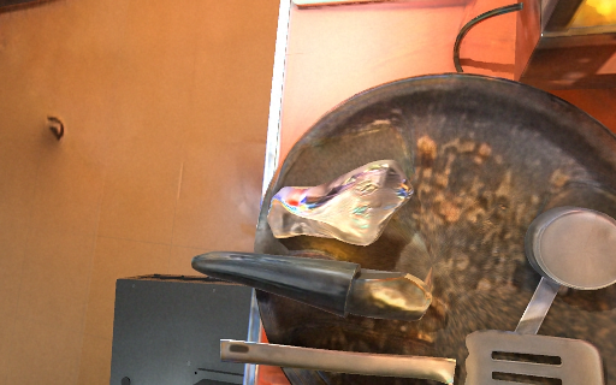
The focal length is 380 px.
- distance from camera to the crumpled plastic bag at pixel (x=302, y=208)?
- 30.9 centimetres.
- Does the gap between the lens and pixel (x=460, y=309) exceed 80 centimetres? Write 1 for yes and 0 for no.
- 0
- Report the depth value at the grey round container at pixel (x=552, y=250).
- 29.2 centimetres.
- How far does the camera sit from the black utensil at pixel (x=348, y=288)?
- 30.4 centimetres.
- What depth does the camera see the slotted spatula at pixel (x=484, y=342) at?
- 33.1 centimetres.
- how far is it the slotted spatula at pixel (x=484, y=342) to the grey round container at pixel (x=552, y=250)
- 10.1 centimetres.
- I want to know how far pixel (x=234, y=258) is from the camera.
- 35.1 centimetres.
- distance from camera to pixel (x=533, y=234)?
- 31.0 centimetres.
